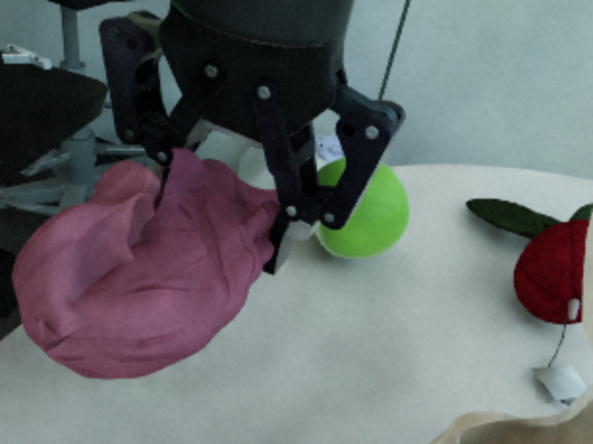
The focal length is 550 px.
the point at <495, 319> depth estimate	380 mm
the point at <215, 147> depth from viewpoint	1701 mm
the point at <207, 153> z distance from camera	1723 mm
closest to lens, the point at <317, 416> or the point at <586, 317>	the point at <586, 317>
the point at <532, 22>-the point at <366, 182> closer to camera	the point at <366, 182>
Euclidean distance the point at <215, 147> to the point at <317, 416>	1468 mm
